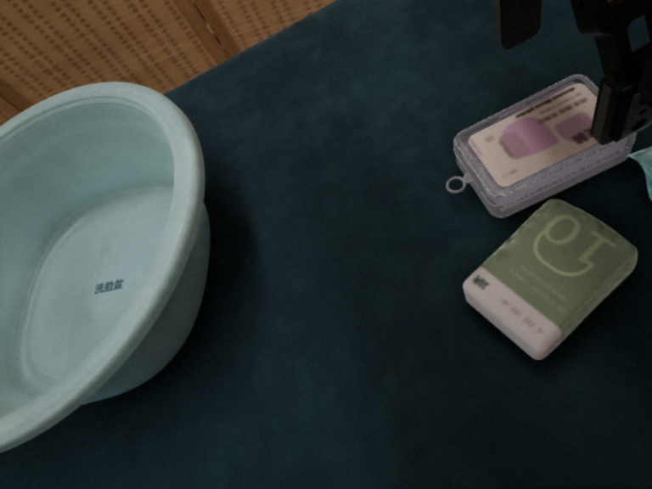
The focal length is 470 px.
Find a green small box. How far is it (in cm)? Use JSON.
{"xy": [539, 283], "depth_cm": 23.6}
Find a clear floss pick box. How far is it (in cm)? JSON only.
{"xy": [494, 149], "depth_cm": 27.9}
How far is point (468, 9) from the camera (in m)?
0.37
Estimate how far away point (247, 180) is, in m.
0.37
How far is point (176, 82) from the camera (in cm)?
109.8
